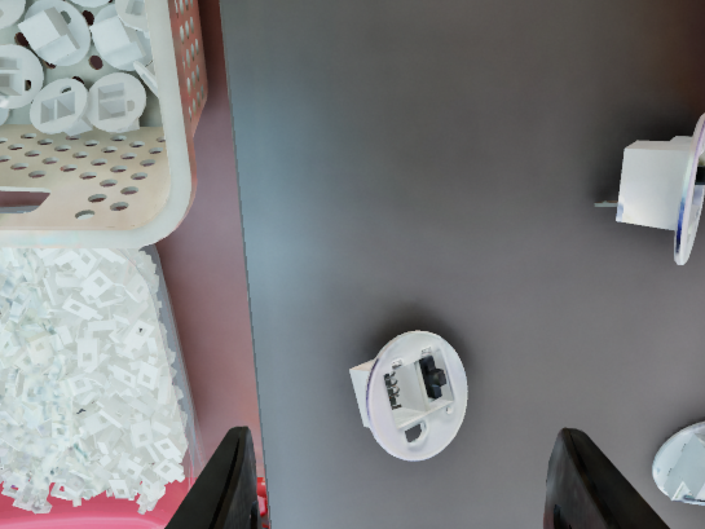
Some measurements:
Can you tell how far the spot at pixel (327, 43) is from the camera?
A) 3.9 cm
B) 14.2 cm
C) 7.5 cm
B
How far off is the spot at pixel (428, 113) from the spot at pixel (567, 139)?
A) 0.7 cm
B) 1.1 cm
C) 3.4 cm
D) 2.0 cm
C
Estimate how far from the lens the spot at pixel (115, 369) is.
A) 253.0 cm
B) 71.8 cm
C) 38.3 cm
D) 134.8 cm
C
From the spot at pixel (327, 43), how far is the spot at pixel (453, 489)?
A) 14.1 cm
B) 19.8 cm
A
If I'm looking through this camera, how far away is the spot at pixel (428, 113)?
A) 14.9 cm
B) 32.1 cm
A
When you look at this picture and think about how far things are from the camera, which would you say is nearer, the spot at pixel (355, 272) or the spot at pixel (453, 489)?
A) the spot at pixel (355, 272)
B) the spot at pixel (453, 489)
A
